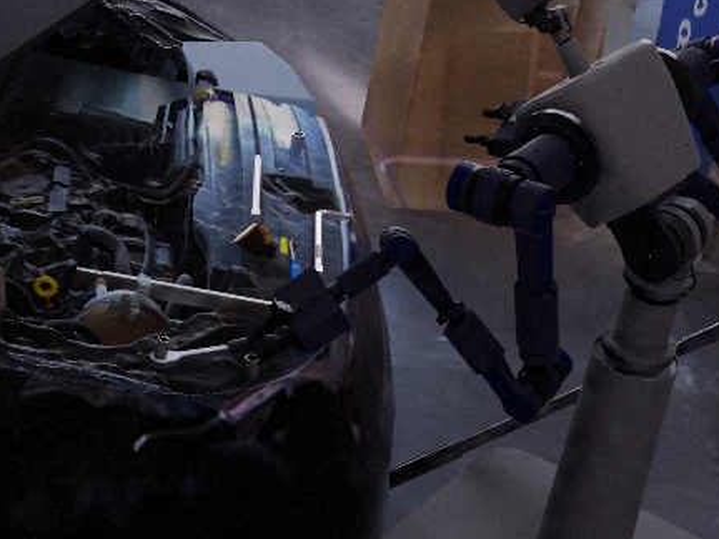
How far apart, point to point, are the long silver pipe at pixel (173, 290) and the thick engine hose at pixel (120, 260)? Roughly is fine. 0.2 m.
How far apart, point to point, are the spot at (155, 315) and the silver extension bar at pixel (257, 180)? Roughly is fine. 0.5 m.
How far apart, point to point, are the thin dark rod at pixel (483, 436) and the spot at (540, 197)? Roughly is fine. 1.1 m.
How far apart, point to point, are the spot at (373, 271) and the spot at (683, 74)? Roughly is fine. 0.8 m.
How far apart, point to point, are the spot at (30, 90) and the spot at (591, 506)? Roughly is fine. 1.3 m.
Looking at this photo, what's the depth of the spot at (683, 74)? Roughly is fine. 4.3 m.
